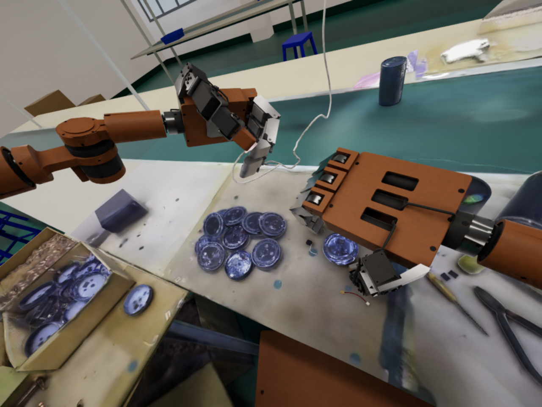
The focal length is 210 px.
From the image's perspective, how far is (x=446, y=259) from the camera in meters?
0.34

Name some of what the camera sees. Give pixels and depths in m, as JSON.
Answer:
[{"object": "dark grey pliers", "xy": [488, 299], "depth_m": 0.287}, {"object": "dark box", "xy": [120, 221], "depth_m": 0.632}]

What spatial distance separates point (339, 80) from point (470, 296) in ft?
2.70

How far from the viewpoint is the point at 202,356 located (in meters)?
0.72

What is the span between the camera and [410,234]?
22.3 cm

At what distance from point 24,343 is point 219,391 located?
53.1 cm

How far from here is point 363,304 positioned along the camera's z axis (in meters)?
0.34

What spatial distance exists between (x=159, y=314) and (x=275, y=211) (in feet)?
1.10

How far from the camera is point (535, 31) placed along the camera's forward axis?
632 mm

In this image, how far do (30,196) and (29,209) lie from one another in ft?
0.53

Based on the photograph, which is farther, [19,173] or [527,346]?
[19,173]

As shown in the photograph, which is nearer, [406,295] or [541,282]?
[541,282]

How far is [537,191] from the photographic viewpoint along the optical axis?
0.30 meters

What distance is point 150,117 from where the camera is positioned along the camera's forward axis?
0.37 m

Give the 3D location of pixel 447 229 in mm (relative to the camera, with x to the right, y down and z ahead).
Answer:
(181, 26, 211)

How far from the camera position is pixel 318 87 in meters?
0.85

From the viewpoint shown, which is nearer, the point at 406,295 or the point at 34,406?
the point at 406,295

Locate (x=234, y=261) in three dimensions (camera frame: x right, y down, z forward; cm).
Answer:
(-7.9, 12.7, 45.1)
